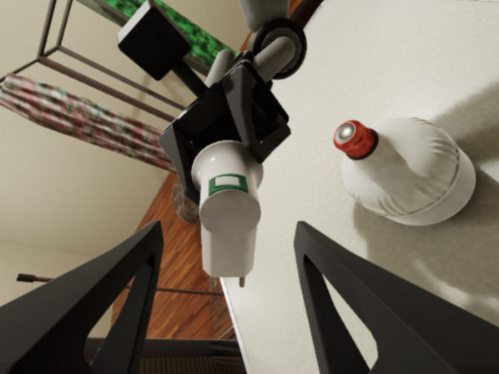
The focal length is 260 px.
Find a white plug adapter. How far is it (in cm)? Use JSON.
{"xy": [227, 195], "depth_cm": 12.8}
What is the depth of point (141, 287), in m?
0.10
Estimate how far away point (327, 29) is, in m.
0.53
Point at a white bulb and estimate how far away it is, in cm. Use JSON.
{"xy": [441, 179], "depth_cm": 21.7}
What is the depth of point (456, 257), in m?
0.26
